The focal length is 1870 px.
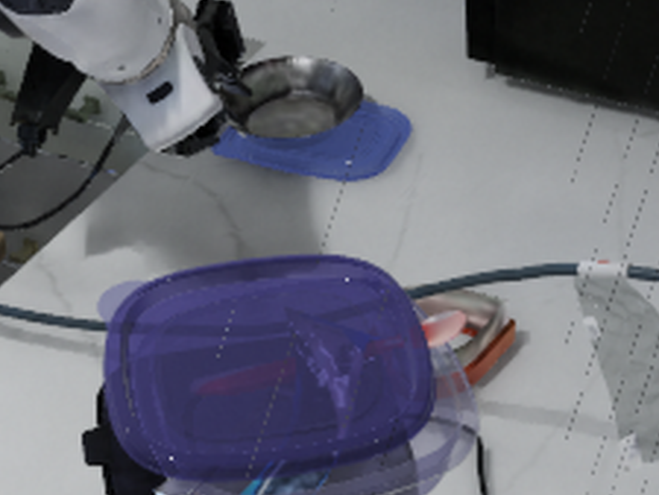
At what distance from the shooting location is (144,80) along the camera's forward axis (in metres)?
1.38

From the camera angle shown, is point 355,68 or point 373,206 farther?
point 355,68

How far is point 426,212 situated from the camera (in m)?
1.60

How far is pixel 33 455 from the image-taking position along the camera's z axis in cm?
139.0

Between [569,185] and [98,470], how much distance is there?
0.50 m

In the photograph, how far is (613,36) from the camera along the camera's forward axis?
64.51 inches

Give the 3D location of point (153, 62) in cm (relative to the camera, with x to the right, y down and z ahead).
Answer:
(-12.9, -13.5, 137.0)

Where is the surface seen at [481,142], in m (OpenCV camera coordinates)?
(0.136, -0.094, 1.674)

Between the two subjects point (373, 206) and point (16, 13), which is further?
point (373, 206)

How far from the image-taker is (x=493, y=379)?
56.07 inches

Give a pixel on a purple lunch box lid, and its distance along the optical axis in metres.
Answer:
[162, 382], 0.989 metres

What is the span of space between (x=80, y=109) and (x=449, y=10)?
42.8cm

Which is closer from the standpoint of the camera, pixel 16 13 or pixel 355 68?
pixel 16 13

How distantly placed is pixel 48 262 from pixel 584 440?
1.599 feet

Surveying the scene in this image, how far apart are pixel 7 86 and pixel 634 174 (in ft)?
2.60

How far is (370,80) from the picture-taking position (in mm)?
1766

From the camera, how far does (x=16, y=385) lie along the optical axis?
4.767 ft

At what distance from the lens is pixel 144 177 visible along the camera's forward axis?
1663mm

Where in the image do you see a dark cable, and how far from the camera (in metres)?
[464, 279], 1.265 metres
